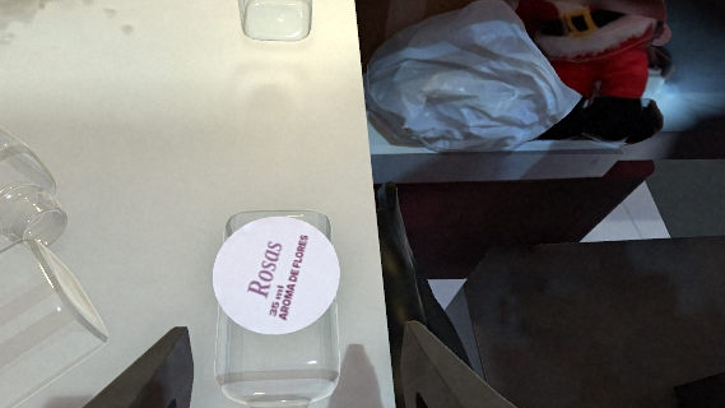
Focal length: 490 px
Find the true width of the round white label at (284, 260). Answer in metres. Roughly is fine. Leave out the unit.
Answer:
0.03
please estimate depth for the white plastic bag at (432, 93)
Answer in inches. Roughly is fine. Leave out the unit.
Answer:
22
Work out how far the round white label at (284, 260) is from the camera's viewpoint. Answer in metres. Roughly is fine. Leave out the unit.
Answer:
0.12
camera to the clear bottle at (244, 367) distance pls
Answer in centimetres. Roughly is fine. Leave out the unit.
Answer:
10
